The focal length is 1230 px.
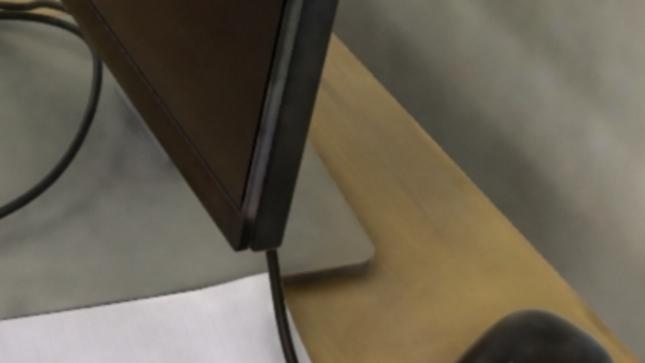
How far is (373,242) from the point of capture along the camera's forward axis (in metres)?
0.631

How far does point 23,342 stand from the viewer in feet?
1.746

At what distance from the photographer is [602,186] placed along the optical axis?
72.3 cm

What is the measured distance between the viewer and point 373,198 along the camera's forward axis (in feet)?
2.163

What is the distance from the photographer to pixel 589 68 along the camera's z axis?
28.07 inches

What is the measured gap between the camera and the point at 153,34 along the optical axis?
1.261 ft

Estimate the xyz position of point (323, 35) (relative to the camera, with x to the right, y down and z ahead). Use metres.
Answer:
(0.000, -0.037, 0.317)

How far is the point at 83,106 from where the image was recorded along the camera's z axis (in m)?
0.672

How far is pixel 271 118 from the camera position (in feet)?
1.075

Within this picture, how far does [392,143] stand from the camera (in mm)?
701

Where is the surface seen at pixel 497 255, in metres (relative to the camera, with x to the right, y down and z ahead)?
(0.091, 0.038, 0.637)

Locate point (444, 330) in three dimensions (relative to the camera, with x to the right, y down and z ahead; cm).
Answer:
(5.8, 7.1, 58.8)
